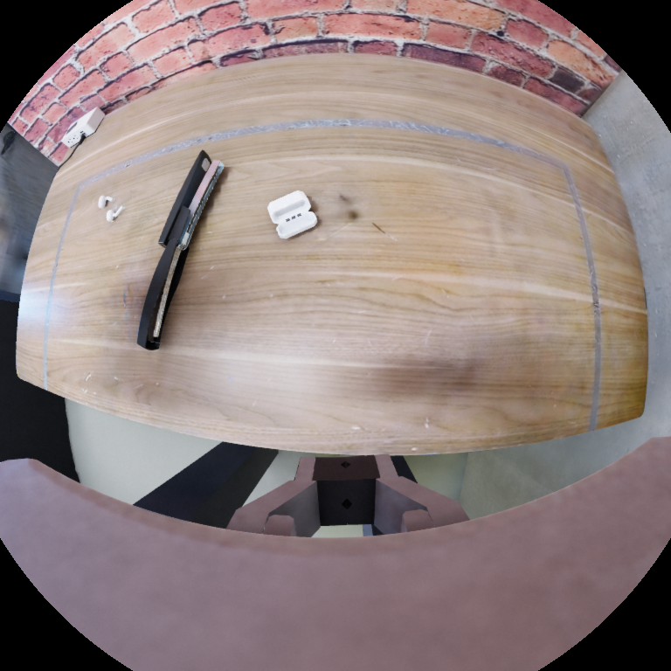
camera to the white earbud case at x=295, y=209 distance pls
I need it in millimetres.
310 millimetres, roughly.
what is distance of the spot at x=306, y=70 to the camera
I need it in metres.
Looks like 0.341 metres.
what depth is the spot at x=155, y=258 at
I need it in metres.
Roughly 0.326 metres.
